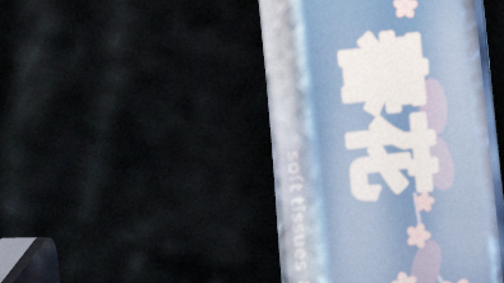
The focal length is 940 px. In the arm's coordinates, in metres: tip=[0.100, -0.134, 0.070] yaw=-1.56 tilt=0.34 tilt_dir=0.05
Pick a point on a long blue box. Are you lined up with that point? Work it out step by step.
Long blue box: at (371, 218)
Going straight down, the gripper lands at: (340, 252)
Gap right in the picture ≈ 0.006 m
Gap up in the picture ≈ 0.007 m
Picture right, in the arm's axes = (cos(yaw), sin(yaw)) = (cos(-1.56), sin(-1.56)) = (0.011, -1.000)
Picture up, in the arm's axes = (-sin(yaw), cos(yaw)) = (1.000, 0.011)
Move = gap right × picture right + gap up × picture up = 0.006 × (0.011, -1.000) + 0.007 × (1.000, 0.011) = (0.007, -0.006) m
Goal = tip + move = (0.100, -0.134) + (0.007, -0.006) = (0.107, -0.140) m
Distance to move = √(0.007² + (-0.006)²) = 0.009 m
Lined up (within 0.02 m)? 0.009 < 0.02, so yes
